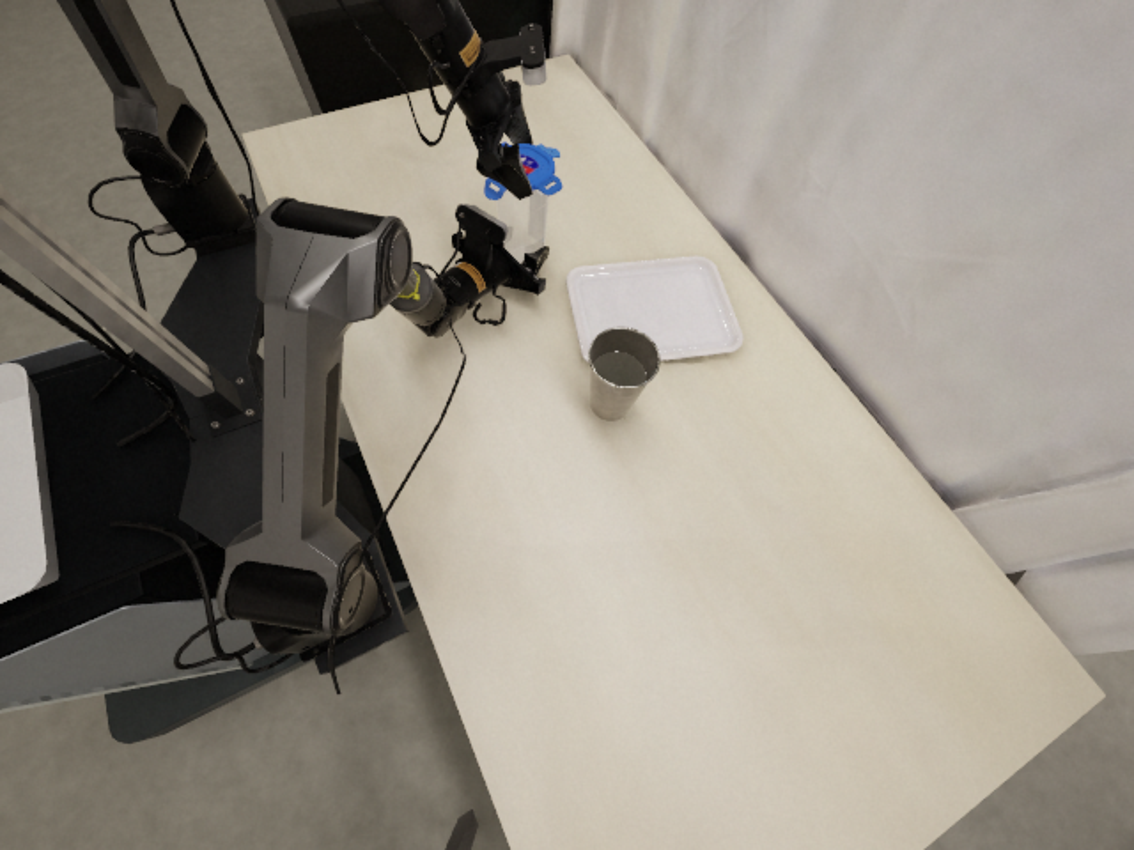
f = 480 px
Give an estimate of the overall length of the silver metal cup.
a: 25.0 cm
b: 12.1 cm
c: 107.5 cm
d: 51.9 cm
b
What gripper opening do I need for the silver metal cup?
a: 8.6 cm
b: 13.4 cm
a
what depth is the silver metal cup at
a: 63.2 cm
b: 108.9 cm
a
